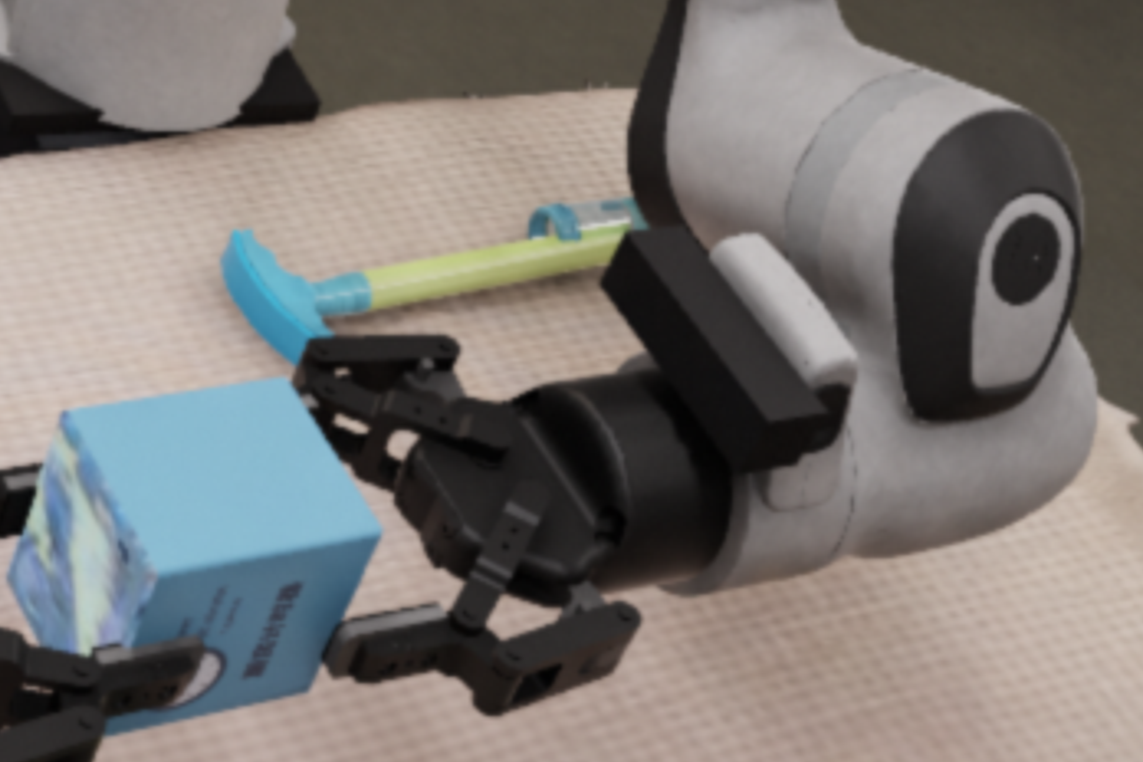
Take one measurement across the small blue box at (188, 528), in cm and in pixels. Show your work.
Physical size ≈ 10.4 cm
Edges: (159, 394), (229, 709)
Apparent size = √((229 - 159)² + (709 - 394)²) = 323 px
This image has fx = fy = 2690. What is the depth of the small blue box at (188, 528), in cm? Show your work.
Distance from the camera = focal length · physical size / apparent size = 2690 · 10.4 / 323 = 86.6 cm
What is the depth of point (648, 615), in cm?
117.2
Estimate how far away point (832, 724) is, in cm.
115.3
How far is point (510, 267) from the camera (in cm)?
129.8
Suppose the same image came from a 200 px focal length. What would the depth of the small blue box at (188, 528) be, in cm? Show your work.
Distance from the camera = focal length · physical size / apparent size = 200 · 10.4 / 323 = 6.4 cm
